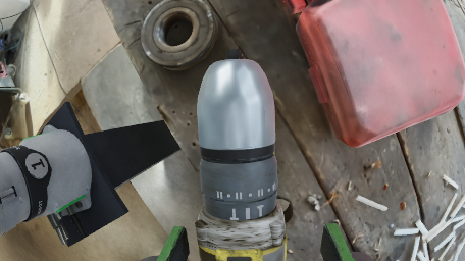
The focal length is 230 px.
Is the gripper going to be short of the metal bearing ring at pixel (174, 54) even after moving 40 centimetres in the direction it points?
Nope
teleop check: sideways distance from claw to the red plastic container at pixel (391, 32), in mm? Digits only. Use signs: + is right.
161
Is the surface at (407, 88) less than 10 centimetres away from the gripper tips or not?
Nope
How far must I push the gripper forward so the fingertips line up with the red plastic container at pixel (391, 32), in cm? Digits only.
11.6
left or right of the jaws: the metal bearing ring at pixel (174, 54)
left
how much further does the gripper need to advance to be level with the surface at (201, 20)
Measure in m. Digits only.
0.182
